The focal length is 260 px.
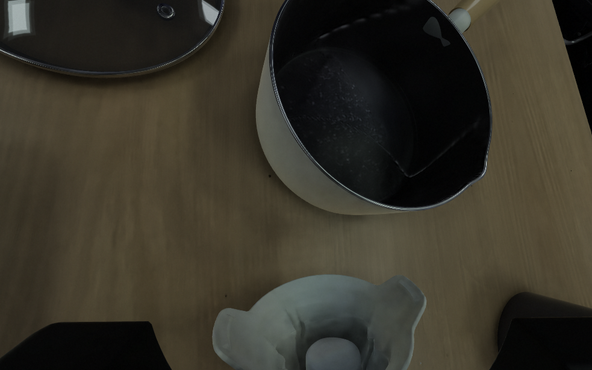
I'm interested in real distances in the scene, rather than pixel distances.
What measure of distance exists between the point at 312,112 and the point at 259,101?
63 millimetres

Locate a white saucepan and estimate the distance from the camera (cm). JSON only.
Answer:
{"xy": [350, 85], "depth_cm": 23.2}

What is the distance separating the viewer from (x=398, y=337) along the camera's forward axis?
112 millimetres

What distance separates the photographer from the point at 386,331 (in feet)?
0.398

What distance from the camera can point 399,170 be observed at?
0.762ft

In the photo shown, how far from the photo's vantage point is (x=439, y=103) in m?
0.214

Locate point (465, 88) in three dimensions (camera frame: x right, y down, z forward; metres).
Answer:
(0.137, -0.078, 0.189)

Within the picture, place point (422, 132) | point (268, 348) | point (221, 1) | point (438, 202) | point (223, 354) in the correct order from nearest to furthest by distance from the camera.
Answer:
point (223, 354), point (268, 348), point (438, 202), point (221, 1), point (422, 132)

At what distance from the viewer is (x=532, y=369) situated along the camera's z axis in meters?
0.041

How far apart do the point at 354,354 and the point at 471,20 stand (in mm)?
253

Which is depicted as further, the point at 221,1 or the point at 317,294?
the point at 221,1

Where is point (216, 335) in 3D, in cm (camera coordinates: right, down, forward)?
(-2.9, 5.7, 10.8)

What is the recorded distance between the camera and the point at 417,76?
0.225 meters

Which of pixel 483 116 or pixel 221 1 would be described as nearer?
pixel 483 116

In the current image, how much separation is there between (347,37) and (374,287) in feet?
0.680

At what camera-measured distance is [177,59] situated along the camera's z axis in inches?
7.36

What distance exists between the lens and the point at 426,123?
0.232m

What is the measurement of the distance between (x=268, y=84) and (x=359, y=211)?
3.73 inches
